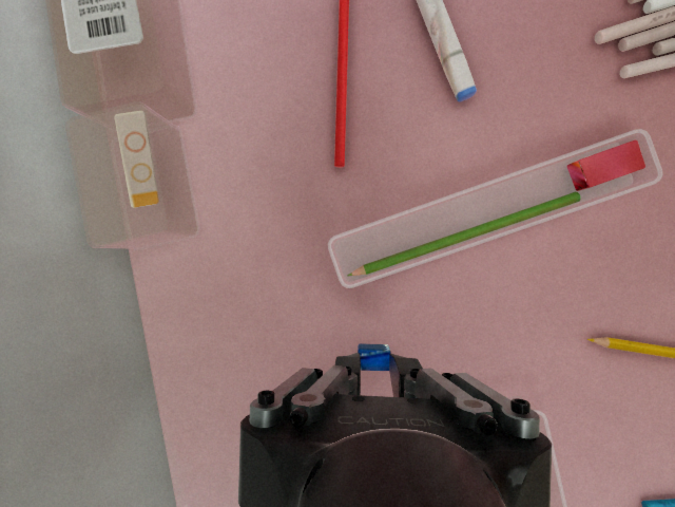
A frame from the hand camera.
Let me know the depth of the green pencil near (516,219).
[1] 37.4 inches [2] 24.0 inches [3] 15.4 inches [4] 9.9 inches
[4] 9.9 inches

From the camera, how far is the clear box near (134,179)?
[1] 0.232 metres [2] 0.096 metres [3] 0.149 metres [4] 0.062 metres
[1] 0.232 metres

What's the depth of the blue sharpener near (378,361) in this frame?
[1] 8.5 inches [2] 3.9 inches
[1] 8.5 inches

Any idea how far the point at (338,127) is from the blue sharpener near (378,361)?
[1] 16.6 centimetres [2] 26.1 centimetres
[1] 16.6 centimetres

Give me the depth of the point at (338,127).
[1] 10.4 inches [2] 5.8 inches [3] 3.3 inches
[1] 10.4 inches

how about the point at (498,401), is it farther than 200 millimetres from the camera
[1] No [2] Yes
[1] No

